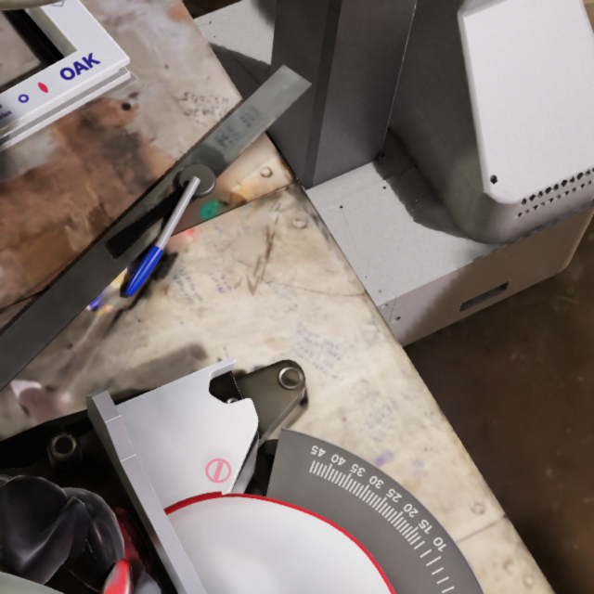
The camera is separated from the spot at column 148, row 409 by 1.08m.
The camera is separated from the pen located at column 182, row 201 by 1.23m.
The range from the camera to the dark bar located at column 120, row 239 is 1.22m.
